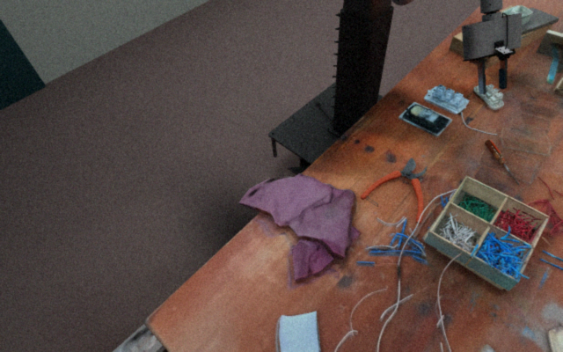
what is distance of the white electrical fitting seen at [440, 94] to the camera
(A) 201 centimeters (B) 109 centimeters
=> B
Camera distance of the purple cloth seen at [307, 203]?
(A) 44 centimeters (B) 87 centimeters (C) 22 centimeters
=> B
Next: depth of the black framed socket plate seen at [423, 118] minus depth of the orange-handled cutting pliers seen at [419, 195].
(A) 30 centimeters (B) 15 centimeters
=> B
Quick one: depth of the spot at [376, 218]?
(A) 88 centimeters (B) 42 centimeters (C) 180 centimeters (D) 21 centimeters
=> A
